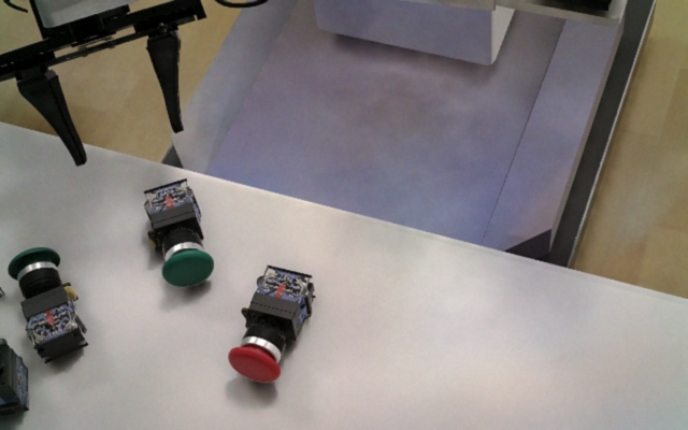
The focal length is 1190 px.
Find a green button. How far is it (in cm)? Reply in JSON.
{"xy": [177, 198], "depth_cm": 87.8}
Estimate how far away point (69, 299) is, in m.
0.847
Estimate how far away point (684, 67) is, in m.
1.846
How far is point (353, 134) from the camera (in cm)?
160.4
